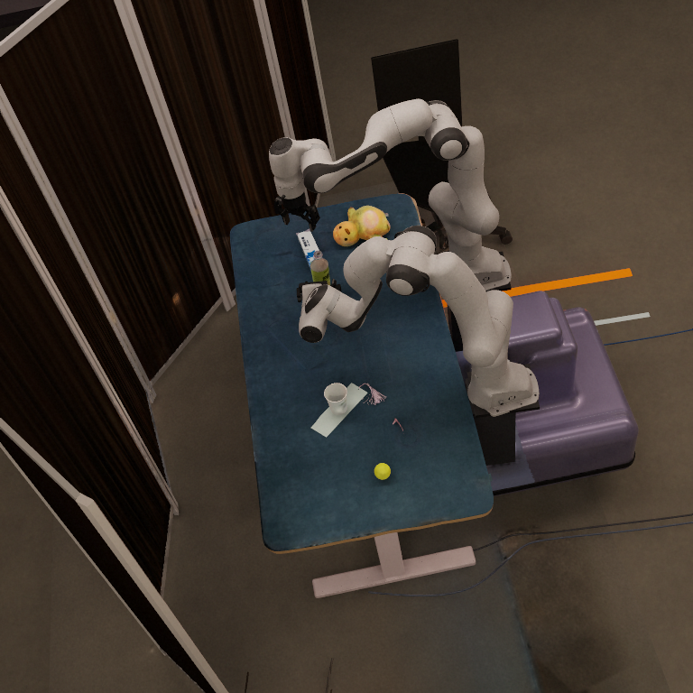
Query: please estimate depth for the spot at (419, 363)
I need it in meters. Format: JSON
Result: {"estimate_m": 3.24}
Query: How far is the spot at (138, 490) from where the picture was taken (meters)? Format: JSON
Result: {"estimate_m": 3.42}
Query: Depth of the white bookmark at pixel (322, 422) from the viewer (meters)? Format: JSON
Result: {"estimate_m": 3.14}
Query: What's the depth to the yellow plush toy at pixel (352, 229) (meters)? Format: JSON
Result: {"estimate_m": 3.55}
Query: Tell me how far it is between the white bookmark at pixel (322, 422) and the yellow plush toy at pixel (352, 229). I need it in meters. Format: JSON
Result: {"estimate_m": 0.79}
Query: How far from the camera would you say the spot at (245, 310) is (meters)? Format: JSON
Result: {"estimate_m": 3.48}
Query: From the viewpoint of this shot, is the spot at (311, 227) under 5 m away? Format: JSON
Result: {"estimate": true}
